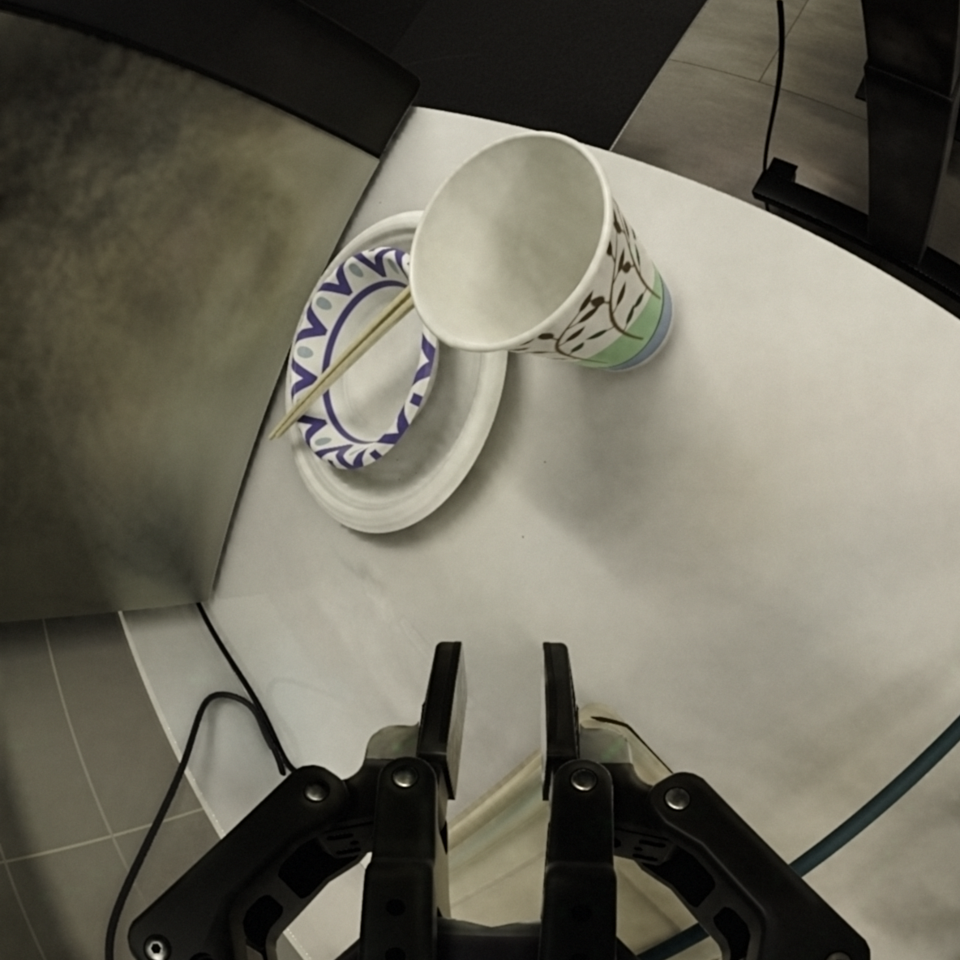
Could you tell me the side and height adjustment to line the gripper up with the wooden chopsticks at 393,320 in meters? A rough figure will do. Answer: left 0.07 and up 0.05
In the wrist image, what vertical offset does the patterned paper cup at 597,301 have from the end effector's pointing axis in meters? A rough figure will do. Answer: up 0.08
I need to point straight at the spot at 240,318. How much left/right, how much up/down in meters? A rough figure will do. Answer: left 0.22 and up 0.05
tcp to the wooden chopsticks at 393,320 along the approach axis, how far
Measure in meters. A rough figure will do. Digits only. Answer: 0.21
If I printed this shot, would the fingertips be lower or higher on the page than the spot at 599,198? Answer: lower
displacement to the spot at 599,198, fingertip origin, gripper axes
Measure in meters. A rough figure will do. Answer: right 0.04, up 0.12 and forward 0.13
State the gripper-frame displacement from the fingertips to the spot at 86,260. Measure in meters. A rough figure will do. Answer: left 0.29, up 0.12 and forward 0.20
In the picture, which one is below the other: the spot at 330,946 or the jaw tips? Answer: the spot at 330,946
